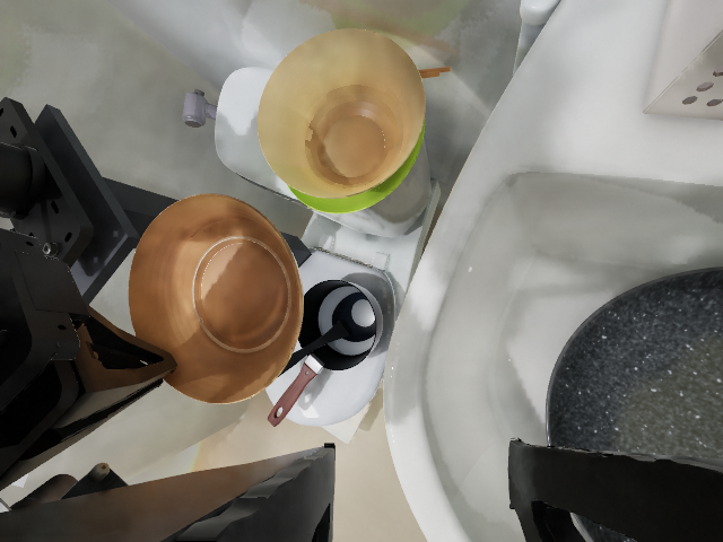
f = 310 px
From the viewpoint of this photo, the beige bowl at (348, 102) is 38.0 centimeters away.
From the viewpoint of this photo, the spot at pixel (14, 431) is 11.5 centimeters away.
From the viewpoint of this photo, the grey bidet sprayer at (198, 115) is 61.2 centimeters away.
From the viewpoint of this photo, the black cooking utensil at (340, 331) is 68.4 centimeters away.
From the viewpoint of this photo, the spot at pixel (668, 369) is 24.6 centimeters away.
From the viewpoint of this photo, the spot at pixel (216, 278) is 22.1 centimeters away.
